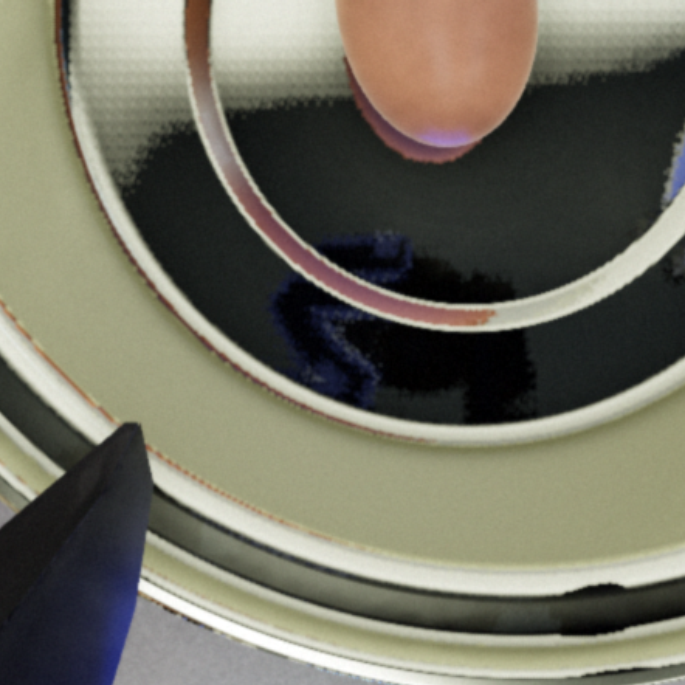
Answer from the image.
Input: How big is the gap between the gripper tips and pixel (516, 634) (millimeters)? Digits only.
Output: 53
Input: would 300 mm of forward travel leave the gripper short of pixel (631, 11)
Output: No
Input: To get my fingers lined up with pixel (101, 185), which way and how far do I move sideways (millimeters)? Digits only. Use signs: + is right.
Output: -76
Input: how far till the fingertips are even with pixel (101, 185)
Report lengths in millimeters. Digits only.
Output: 119
